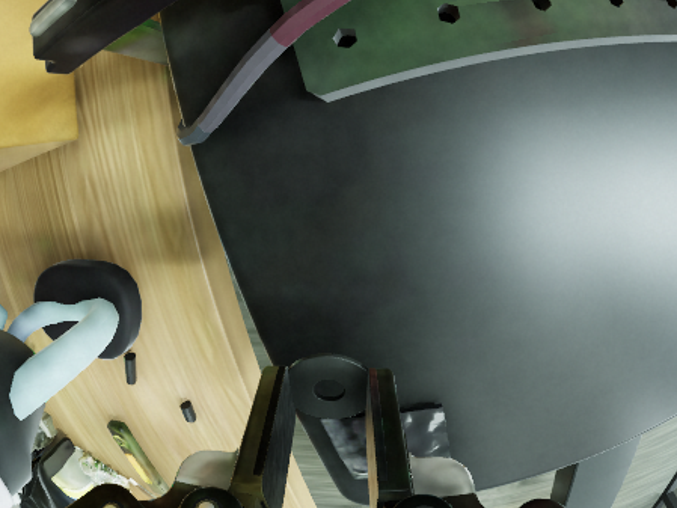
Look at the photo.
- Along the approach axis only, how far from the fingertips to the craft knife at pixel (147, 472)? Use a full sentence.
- Measured along the approach axis, the fingertips are short of the craft knife at pixel (147, 472) by 9.0 cm.
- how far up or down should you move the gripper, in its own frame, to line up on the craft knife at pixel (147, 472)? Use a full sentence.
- The up/down offset of the craft knife at pixel (147, 472) from the tool axis, in the gripper frame, is 25.3 cm down.
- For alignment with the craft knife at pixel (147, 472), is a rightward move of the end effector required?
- No.
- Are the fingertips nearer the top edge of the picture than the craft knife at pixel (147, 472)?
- Yes.
